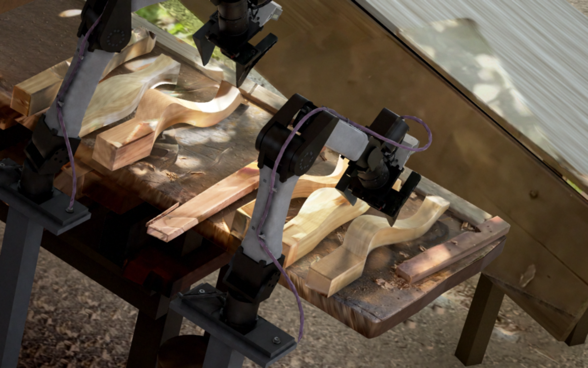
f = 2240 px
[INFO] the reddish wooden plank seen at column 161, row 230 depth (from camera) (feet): 14
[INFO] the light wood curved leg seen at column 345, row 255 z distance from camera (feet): 14
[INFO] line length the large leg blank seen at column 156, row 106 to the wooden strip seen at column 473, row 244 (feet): 2
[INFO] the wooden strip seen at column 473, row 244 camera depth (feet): 15
